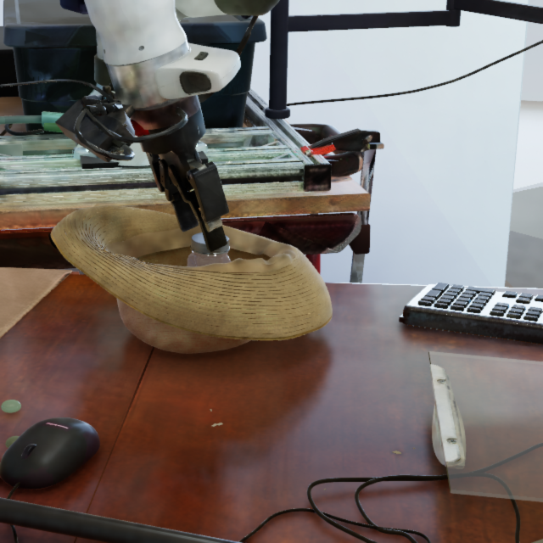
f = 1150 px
Distance of the black keyboard seen at [517, 321] relative to the straw hat seen at [280, 273] (feet)? Format: JSON

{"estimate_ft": 0.9}

Distance of the black cable seen at [388, 478] relative to the black computer mouse seen at [64, 443] (feet)? Format: JSON

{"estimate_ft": 0.9}

Distance of point [46, 120] relative to point [533, 332] (feet)? Format: JSON

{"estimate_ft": 2.5}

